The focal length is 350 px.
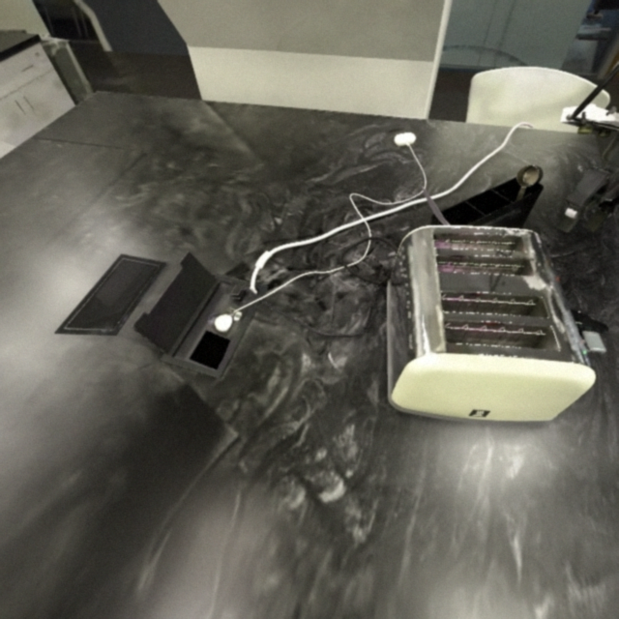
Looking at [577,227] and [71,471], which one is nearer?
[71,471]

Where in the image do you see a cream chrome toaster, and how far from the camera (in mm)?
(515, 327), 466 mm

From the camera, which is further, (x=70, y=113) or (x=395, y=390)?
(x=70, y=113)

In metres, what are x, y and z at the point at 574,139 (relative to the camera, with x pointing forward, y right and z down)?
(1.011, 0.770, -0.494)

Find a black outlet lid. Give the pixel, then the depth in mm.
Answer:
[179, 302], 691 mm

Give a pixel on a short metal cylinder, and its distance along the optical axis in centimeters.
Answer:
(523, 174), 74.2 centimeters

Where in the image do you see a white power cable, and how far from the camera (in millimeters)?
(261, 260), 746 millimeters

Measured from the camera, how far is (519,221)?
76.5 centimetres

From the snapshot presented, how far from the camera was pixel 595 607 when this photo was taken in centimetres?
42.1

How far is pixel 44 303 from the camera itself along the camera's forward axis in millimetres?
761

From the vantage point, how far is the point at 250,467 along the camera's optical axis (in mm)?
537

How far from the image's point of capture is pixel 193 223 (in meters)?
0.889

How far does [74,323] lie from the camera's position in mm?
720

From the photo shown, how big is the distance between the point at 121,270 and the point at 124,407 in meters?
0.346

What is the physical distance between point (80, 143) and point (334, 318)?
1.112 m

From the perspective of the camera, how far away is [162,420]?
0.590 metres

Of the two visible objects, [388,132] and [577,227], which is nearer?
[577,227]

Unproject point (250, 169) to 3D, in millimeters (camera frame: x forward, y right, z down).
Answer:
(1019, -172, -410)

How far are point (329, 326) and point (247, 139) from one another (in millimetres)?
767

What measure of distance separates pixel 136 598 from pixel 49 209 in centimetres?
96.6

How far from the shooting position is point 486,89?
1.368 metres
